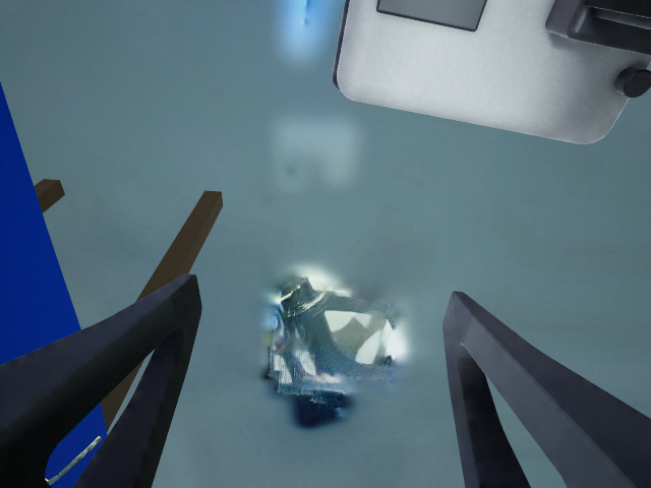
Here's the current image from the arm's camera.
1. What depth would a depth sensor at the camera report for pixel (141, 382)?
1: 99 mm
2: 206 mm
1
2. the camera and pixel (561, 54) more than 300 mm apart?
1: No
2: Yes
2
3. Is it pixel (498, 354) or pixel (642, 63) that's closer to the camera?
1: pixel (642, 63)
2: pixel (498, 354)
2
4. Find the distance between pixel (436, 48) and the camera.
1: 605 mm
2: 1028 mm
1
